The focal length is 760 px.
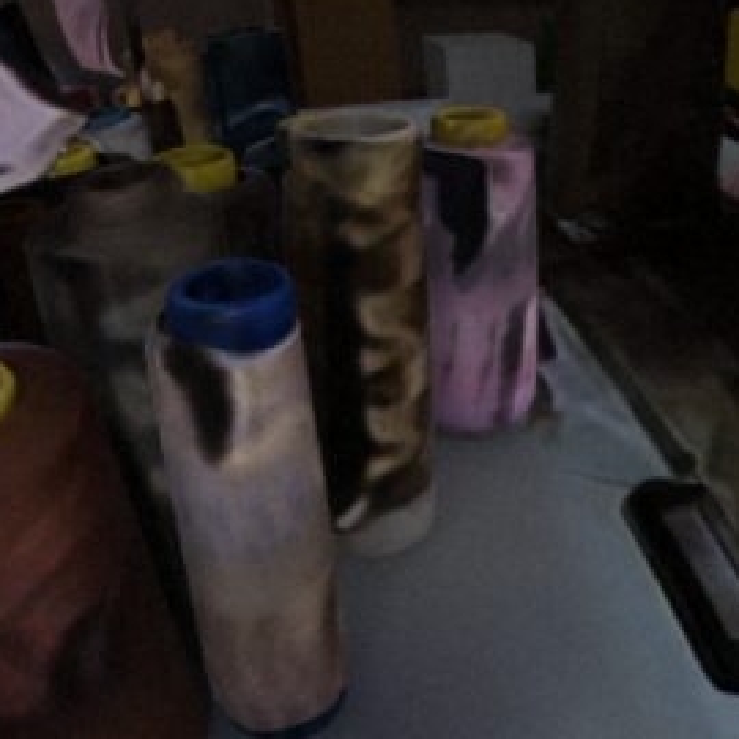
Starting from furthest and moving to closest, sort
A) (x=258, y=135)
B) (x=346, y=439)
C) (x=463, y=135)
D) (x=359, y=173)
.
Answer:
(x=258, y=135)
(x=463, y=135)
(x=346, y=439)
(x=359, y=173)

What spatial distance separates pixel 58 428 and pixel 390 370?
10.1 centimetres

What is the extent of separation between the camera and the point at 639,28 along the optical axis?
0.36 m

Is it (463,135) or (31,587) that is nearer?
(31,587)

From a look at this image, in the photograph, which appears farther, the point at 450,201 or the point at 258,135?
the point at 258,135

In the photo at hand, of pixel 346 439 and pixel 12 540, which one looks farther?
pixel 346 439

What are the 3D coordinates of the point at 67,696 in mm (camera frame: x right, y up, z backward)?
(-47, -53, -108)

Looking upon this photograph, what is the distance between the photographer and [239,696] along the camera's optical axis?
155mm

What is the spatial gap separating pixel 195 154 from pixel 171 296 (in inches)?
4.03

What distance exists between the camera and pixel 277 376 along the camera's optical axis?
0.392 ft

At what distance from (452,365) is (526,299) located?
32 millimetres

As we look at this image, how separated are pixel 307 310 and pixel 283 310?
0.07m

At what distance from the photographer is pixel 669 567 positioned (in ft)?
0.68

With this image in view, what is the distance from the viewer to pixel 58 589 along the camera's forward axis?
10.2 cm

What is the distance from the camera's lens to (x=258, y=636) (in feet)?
0.47

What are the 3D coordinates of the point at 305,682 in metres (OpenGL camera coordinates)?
(-0.012, -0.067, -0.154)

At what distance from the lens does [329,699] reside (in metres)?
0.16

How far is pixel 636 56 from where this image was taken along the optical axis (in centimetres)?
36.7

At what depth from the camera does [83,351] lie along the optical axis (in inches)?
5.67

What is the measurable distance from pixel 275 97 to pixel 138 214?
29.2 cm

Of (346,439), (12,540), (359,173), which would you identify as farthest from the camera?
(346,439)

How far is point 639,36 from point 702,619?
0.30 m

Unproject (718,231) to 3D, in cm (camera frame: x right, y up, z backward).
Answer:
(20.0, 7.7, -40.1)
